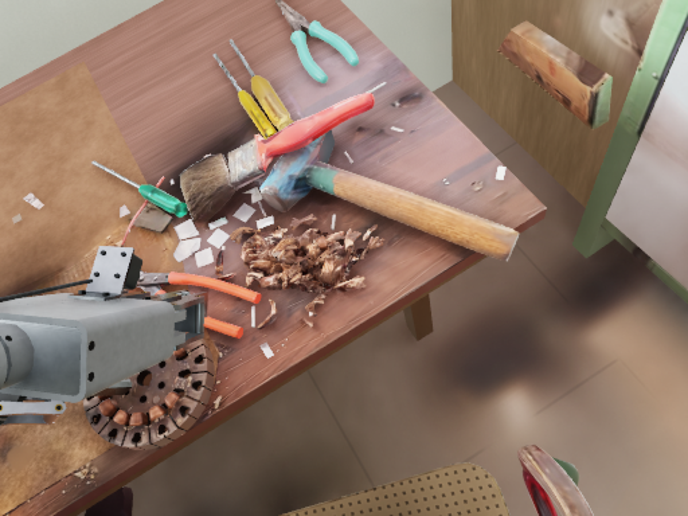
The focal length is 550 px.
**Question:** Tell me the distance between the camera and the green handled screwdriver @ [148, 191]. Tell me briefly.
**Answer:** Somewhere near 649 millimeters.

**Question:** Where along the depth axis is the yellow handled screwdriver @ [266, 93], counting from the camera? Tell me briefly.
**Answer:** That's 679 millimeters.

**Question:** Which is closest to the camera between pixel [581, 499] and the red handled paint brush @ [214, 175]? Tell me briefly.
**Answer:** That's pixel [581, 499].

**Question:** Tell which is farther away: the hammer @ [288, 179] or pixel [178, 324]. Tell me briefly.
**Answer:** The hammer @ [288, 179].

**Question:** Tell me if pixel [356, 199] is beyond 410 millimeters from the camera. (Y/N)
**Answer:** Y

